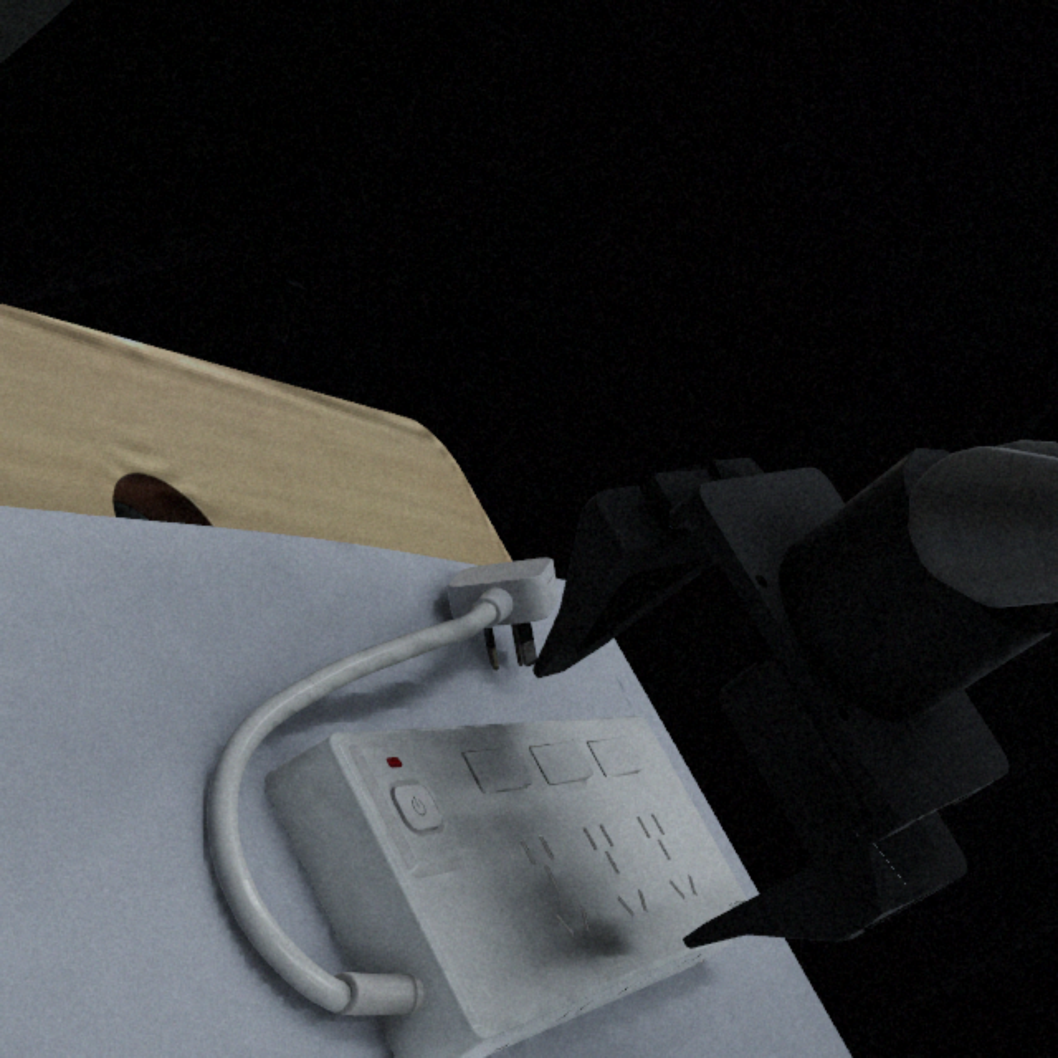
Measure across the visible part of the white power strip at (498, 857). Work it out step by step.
Real size ≈ 9.0 cm
Endpoints: (442, 727), (569, 1019)
Size in pixels = √((569 − 442)² + (1019 − 727)²) = 318 px
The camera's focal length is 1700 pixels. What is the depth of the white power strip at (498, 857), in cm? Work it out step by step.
Distance from the camera = focal length × real size / size in pixels = 1700 × 9.0 / 318 = 48.1 cm
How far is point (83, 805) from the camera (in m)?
0.39
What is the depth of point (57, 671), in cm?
40.5
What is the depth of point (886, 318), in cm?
144.9
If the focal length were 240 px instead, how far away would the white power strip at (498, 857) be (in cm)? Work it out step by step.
Distance from the camera = focal length × real size / size in pixels = 240 × 9.0 / 318 = 6.8 cm
